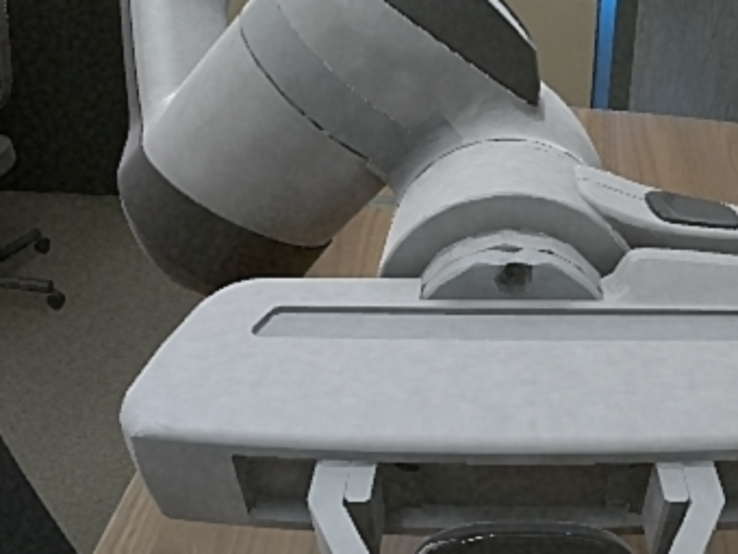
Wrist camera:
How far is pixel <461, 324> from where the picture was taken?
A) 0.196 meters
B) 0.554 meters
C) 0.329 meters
A
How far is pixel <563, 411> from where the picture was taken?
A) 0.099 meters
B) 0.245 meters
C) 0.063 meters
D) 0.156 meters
D
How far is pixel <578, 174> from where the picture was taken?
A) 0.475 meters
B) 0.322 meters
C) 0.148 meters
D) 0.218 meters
D
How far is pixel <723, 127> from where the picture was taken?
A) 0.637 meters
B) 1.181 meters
A
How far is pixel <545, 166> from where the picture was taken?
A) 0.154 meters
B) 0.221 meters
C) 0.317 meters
B
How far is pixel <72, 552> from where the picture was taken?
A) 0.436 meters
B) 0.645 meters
B
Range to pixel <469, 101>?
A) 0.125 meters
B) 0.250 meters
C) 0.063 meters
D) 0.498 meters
B
